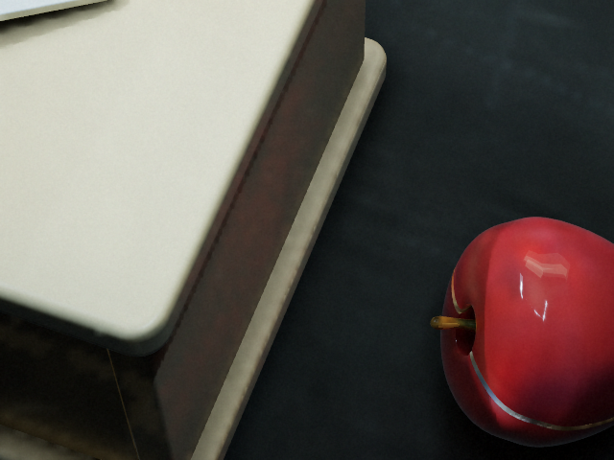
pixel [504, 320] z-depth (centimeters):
38.8
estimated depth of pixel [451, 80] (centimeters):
48.1
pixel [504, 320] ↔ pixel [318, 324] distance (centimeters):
6.9
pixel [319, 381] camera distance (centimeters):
43.5
